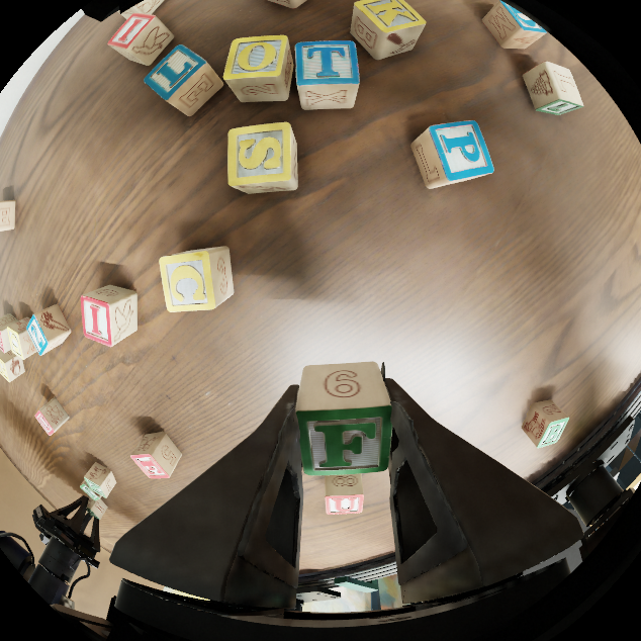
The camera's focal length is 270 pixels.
which is deeper pixel x=568, y=285 or the cube at x=266, y=67
Use a full sentence.
When pixel x=568, y=285 and the cube at x=266, y=67 are compared by camera distance, the farther is pixel x=568, y=285.

From the viewpoint of this shot, is pixel x=348, y=26 under 0.05 meters away? Reply YES or NO.
NO.

I want to know how far pixel x=493, y=327 is from the camera. [m] A rough figure will do. Tell me briefly.
The depth of pixel x=493, y=327 is 0.16 meters.

Please give distance of the cube at x=266, y=67 from pixel x=325, y=343. [m] A rough figure will do. Use a full sentence.
The segment joining the cube at x=266, y=67 and pixel x=325, y=343 has a length of 0.16 meters.

Along the viewing direction, how far away is pixel x=248, y=109 (m)? A rough figure will do. Use a full sentence.
From the viewpoint of this photo, pixel x=248, y=109 is 0.12 meters away.

Between pixel x=325, y=343 and pixel x=350, y=471, which is at greater depth? Use a full sentence.
Of pixel x=325, y=343 and pixel x=350, y=471, the camera is farther from pixel x=325, y=343.

How far does pixel x=430, y=138 lie from the point of view of this shot (m)? A rough figure will do. Tell me briefly.
The image puts pixel x=430, y=138 at a depth of 0.10 meters.

